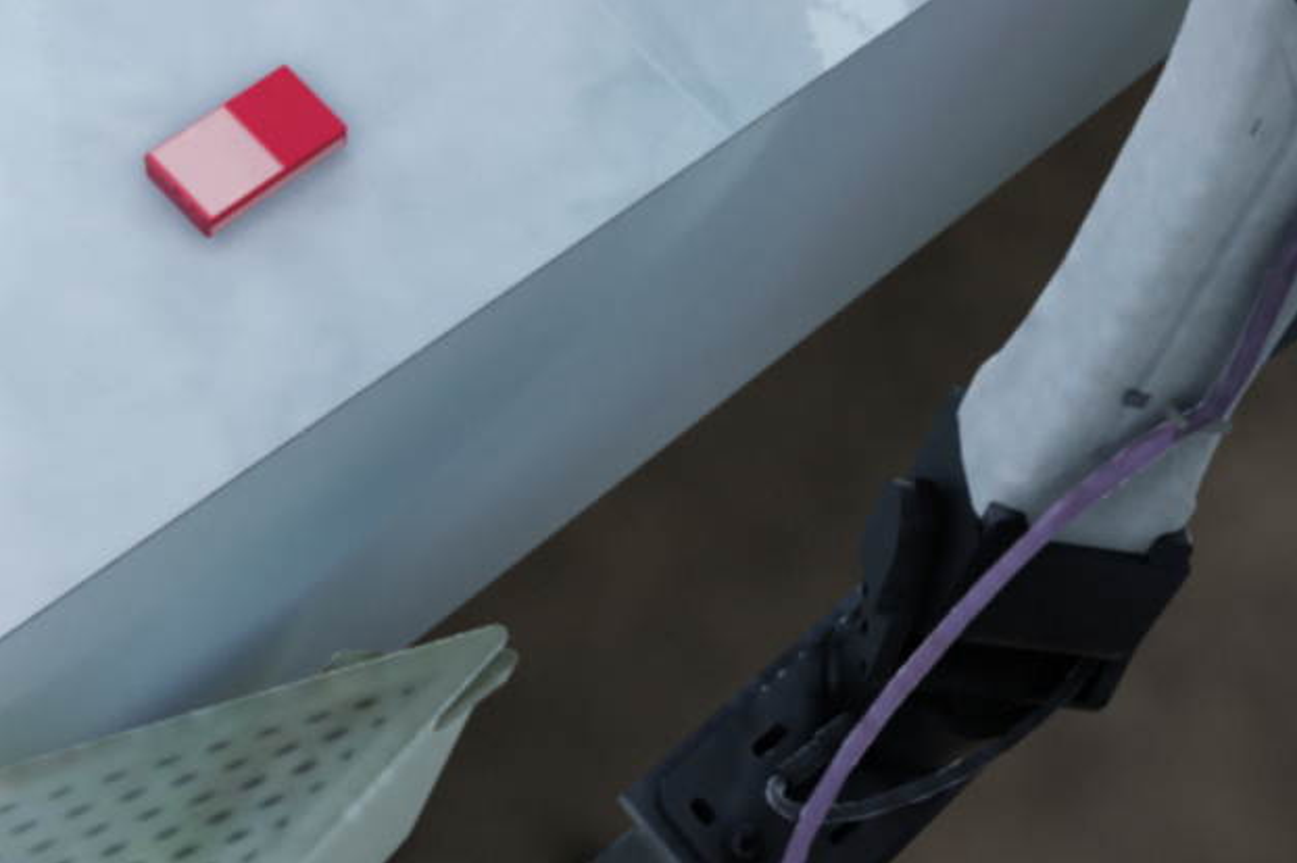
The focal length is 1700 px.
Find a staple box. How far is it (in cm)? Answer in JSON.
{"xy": [242, 174], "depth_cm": 64.0}
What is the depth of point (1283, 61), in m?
0.376
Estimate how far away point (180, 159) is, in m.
0.636
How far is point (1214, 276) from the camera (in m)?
0.419
